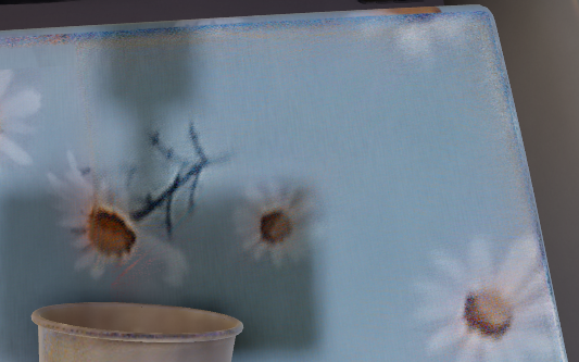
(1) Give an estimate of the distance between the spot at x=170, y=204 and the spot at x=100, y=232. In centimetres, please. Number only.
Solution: 3.5
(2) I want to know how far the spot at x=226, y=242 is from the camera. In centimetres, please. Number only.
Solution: 23.6
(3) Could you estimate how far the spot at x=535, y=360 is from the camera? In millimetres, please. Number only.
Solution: 252
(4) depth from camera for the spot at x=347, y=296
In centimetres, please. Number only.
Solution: 24.2
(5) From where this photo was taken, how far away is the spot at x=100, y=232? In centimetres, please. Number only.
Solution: 22.5
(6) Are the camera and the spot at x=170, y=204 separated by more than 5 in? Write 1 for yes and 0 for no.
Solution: 1
